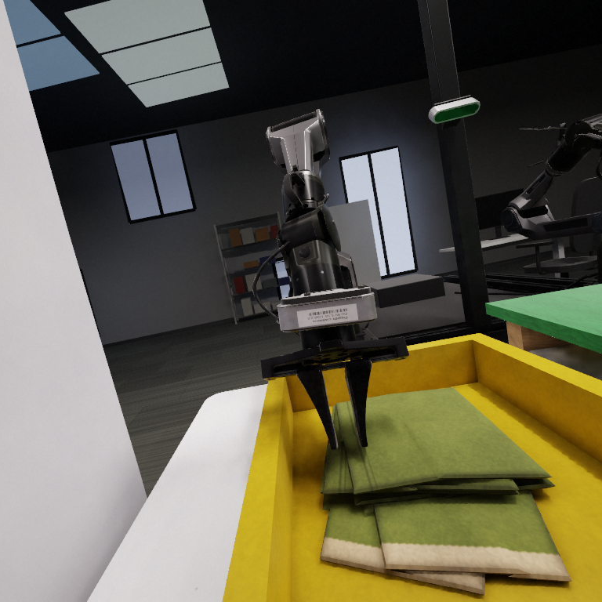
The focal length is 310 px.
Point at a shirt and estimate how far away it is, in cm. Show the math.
Position in the image: (418, 520)
Edges: (323, 506), (551, 482)
Span in the image = sqrt((551 - 323)**2 + (506 - 482)**2) = 229 px
Real span ~ 17.4 cm
Depth = focal length * real span / span in the image = 310 * 17.4 / 229 = 23.6 cm
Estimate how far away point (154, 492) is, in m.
0.346
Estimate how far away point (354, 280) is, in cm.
63.5
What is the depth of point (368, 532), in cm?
23.4
